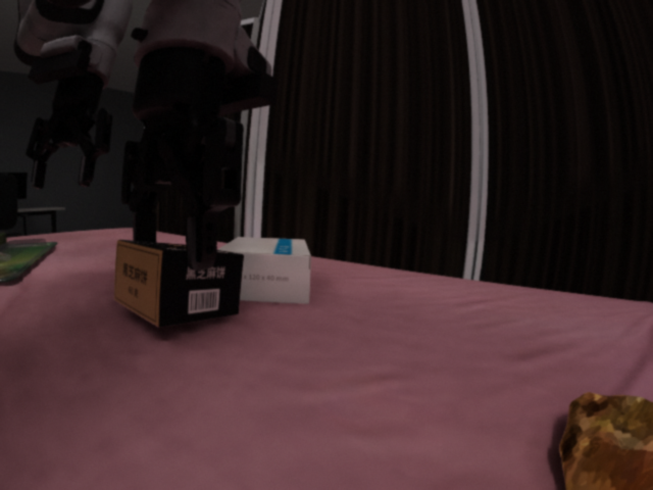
What is the distance between the camera and the point at column 375, row 417?
a. 27.6 cm
b. 12.8 cm
Answer: b
Of the point at column 462, row 355 and the point at column 359, row 62, which has the smaller depth?
a. the point at column 462, row 355
b. the point at column 359, row 62
Answer: a
I want to know how far the point at column 261, row 459 is from the camera.
a. 9.6 cm
b. 19.8 cm
c. 2.3 cm
d. 4.7 cm
Answer: a
Distance of the point at column 323, row 160 from the lens?
a. 84.8 cm
b. 16.9 cm
c. 28.9 cm
d. 49.5 cm
Answer: a
Distance of the point at column 323, row 160 relative to the point at column 462, row 355?
a. 151.7 cm
b. 639.9 cm
c. 73.9 cm
d. 311.6 cm
Answer: c
Give me the direct distance from the point at column 261, row 459 to the point at column 509, row 446.
a. 10.7 cm
b. 15.3 cm
Answer: a
